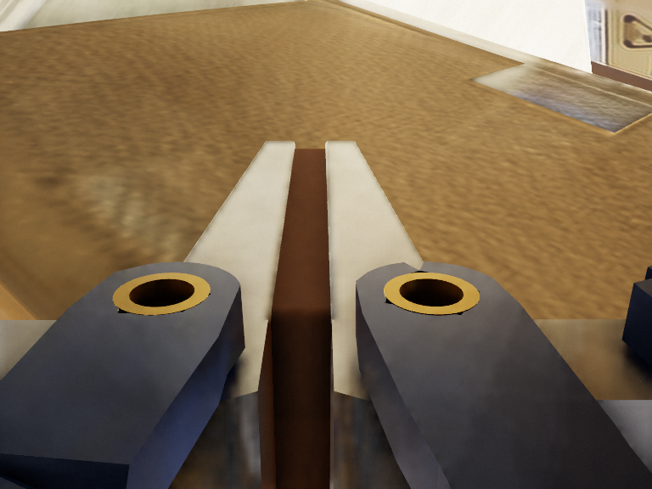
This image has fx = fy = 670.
The spot at (241, 249) or the spot at (522, 182), which one's closer?
Answer:
The spot at (241, 249)
The spot at (311, 149) or the spot at (115, 56), which one's closer?
Answer:
The spot at (311, 149)
The spot at (623, 145) or the spot at (103, 118), which one's closer?
Answer:
The spot at (103, 118)
distance from camera to the spot at (2, 286)?
Answer:
0.110 m
what's the real distance the spot at (522, 182) to the spot at (623, 145)
Answer:
0.053 m
